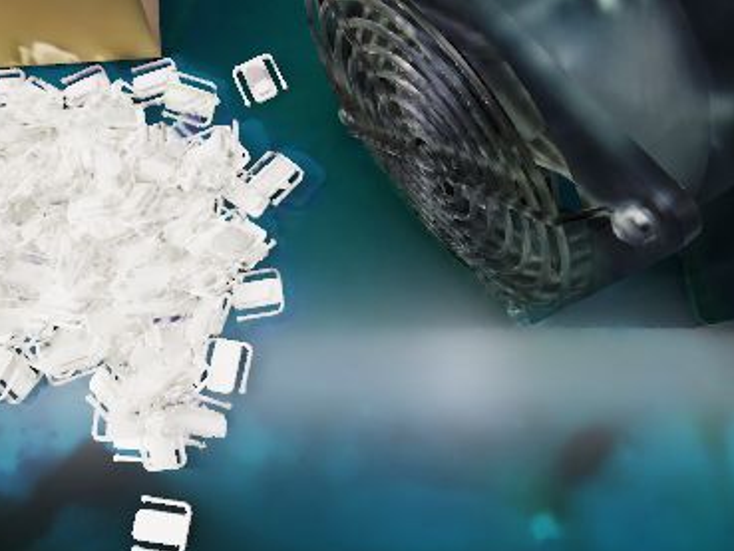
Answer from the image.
Please tell me whether the black fan at (504, 94) or the loose white clip at (261, 92) is farther from the camera.
Answer: loose white clip
The surface at (729, 211): more than 32 centimeters from the lens or not? Answer yes or no.
Answer: no
What is the distance between the camera and the surface at (174, 514) (cm)?
Answer: 18.9
Is the surface at (555, 361) or is the surface at (201, 104) the farther one from the camera?
Answer: surface at (201, 104)
